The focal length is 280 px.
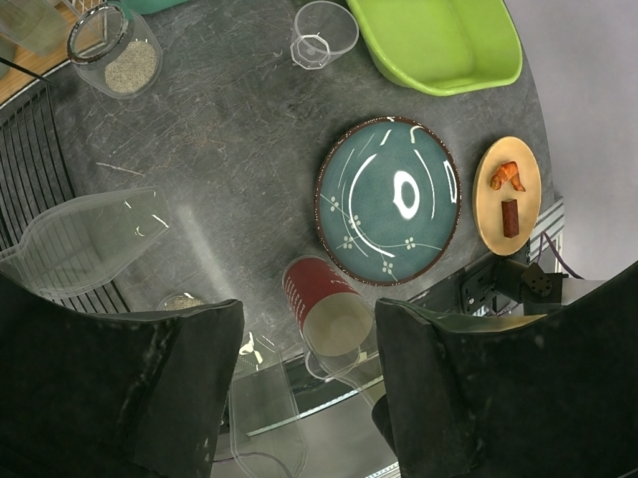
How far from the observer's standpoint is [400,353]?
7.4cm

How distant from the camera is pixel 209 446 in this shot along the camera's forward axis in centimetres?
6.2

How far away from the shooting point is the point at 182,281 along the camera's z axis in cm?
29.7

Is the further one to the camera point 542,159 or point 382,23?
point 542,159

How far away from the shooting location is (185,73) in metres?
0.247

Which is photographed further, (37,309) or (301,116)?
(301,116)

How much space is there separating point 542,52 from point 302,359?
0.745 metres

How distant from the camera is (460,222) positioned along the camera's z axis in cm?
39.0

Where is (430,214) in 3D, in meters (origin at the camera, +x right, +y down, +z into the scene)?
(0.152, -0.034, 0.359)

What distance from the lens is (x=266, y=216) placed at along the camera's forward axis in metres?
0.309

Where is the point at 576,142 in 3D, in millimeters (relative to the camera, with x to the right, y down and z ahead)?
(550, -206, 388)

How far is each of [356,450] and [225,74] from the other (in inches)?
26.53

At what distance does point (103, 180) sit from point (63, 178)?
62mm

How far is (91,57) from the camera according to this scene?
13.6 cm

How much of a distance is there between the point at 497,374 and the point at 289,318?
13.01 inches

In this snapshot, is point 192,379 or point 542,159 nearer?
point 192,379

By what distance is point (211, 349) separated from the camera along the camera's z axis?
0.075 m
